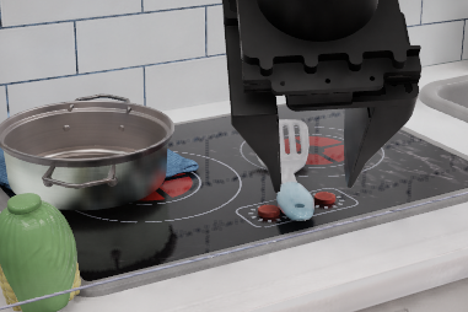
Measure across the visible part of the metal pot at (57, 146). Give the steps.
Physical span ≈ 9.1 cm
Edge pixels: (6, 170), (171, 137)
Span in pixels = √((171 - 6)² + (170 - 137)²) = 168 px
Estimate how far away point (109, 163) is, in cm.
51.5
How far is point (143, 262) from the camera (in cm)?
48.1
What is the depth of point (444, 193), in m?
0.565
